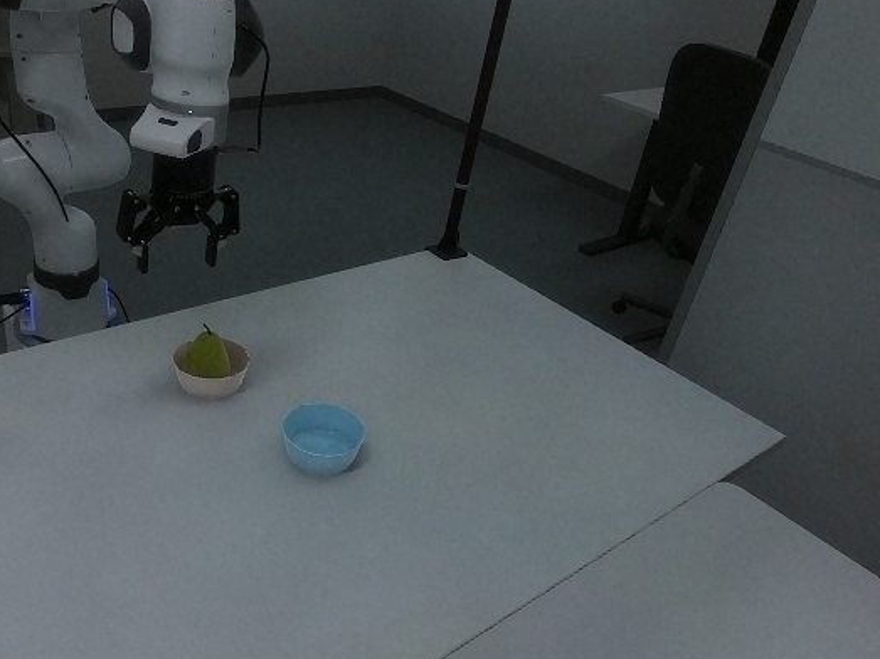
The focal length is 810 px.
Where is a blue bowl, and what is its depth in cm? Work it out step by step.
Location: (313, 441)
Opposite edges: (284, 438), (364, 438)
Span in the image = 364 - 284 = 80 px
True span ≈ 11.6 cm
Depth = focal length · true span / span in the image = 810 · 11.6 / 80 = 117.5 cm
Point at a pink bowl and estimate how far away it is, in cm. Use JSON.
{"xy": [243, 358], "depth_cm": 129.1}
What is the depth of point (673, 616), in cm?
97.9
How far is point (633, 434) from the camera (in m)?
1.290
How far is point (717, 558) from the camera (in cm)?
107.1
